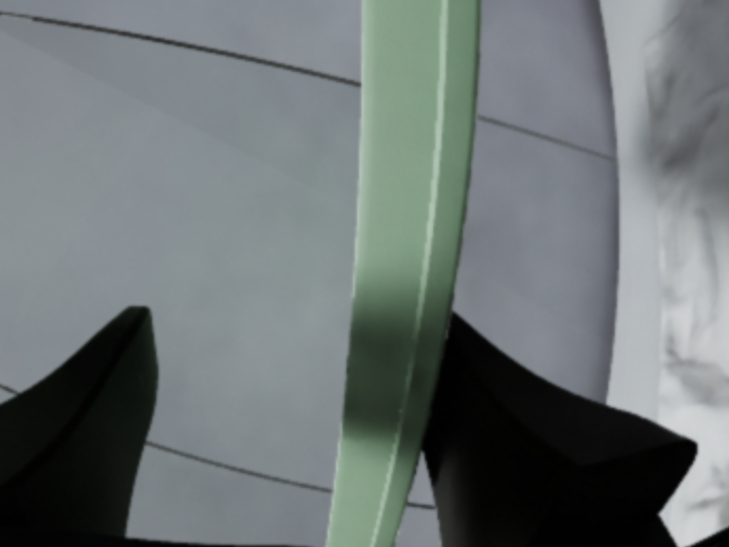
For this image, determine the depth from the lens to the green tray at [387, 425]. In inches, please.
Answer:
3.8 inches
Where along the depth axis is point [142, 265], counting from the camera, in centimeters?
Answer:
45.4 centimeters
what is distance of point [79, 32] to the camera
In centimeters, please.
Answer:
48.4 centimeters
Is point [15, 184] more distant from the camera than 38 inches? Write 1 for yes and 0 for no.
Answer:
0
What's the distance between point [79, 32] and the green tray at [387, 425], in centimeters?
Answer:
58.8 centimeters
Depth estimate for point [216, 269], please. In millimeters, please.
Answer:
467 millimeters
